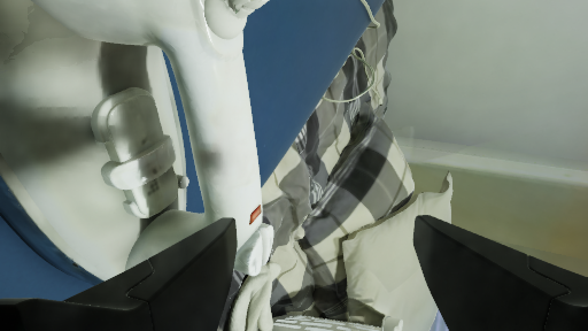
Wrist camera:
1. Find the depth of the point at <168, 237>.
20.1 centimeters
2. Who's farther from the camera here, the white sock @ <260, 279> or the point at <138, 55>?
the white sock @ <260, 279>
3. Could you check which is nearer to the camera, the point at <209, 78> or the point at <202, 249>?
the point at <202, 249>
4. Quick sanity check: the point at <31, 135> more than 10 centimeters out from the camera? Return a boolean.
true
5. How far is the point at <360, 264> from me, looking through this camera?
76.6 centimeters
